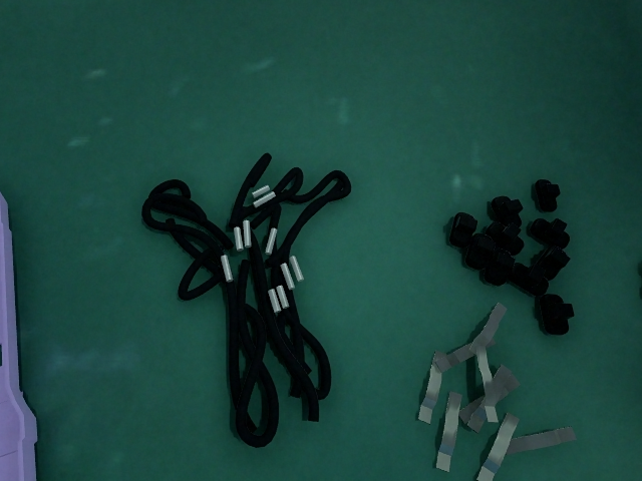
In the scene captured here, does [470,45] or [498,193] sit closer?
[498,193]

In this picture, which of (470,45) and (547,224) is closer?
(547,224)

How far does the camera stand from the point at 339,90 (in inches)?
6.55

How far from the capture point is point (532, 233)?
0.474 feet

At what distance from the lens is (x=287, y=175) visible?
14.3 cm

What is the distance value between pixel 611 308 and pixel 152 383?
0.139 m

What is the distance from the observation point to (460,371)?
0.125 meters

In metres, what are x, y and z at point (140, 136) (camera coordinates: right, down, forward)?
(-0.063, -0.036, 0.150)

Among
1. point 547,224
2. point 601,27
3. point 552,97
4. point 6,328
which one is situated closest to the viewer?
point 6,328

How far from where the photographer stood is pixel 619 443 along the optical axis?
0.394 feet

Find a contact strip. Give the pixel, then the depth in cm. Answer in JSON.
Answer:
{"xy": [448, 443], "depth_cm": 11.3}

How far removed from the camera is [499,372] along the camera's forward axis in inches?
4.81

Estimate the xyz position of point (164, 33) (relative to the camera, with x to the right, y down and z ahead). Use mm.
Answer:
(-63, -83, 172)

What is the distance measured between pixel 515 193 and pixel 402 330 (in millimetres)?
66

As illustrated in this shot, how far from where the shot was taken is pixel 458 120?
16.5cm

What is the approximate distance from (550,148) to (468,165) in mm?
33

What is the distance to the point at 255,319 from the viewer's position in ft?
0.397
